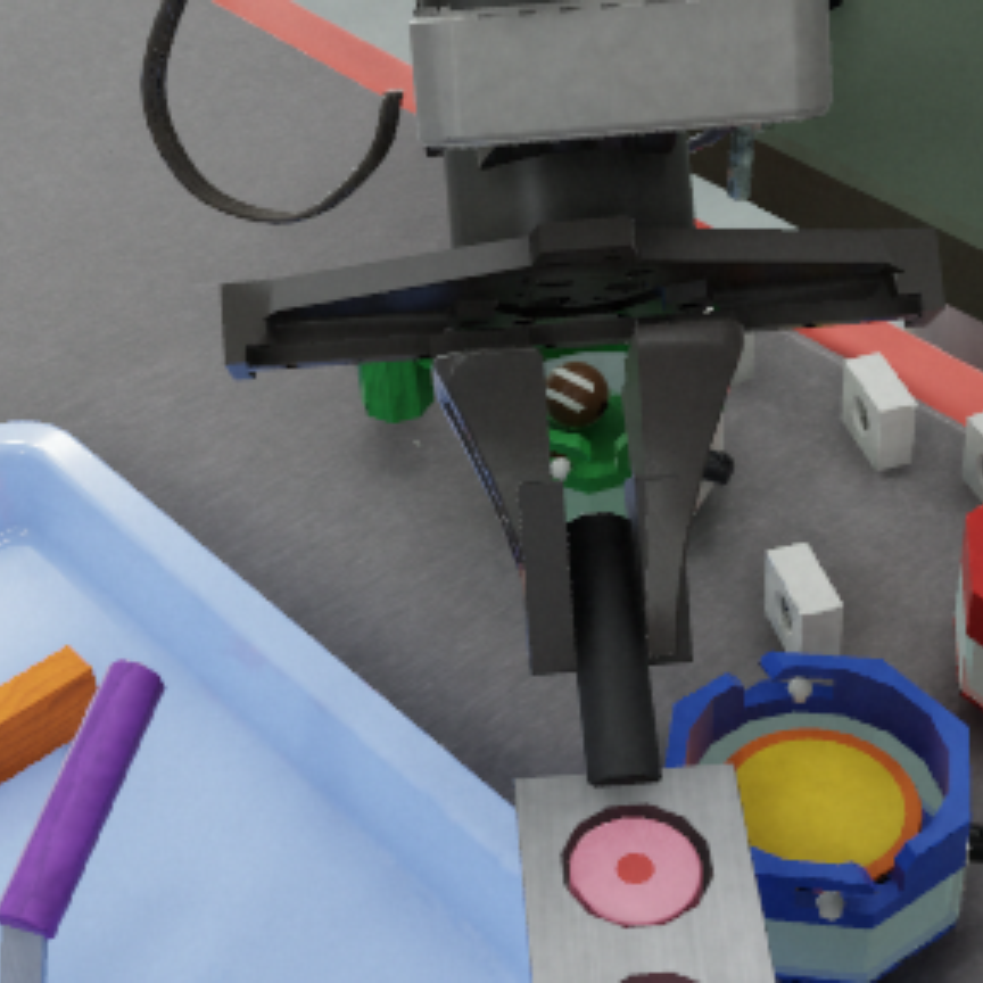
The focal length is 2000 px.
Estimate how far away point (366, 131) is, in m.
0.875
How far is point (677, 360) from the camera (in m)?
0.436
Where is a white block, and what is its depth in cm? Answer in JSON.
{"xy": [817, 609], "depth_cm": 59.2}
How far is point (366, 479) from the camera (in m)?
0.696
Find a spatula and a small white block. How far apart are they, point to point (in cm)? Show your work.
Spatula: pixel (59, 827), depth ≈ 49.7 cm
Small white block: pixel (865, 383), depth ≈ 67.1 cm
Gap across the image ≈ 26.6 cm
Depth gap = 67.1 − 49.7 = 17.4 cm
Total distance = √(gap across the image² + depth gap²) = √(26.6² + 17.4²) = 31.8 cm
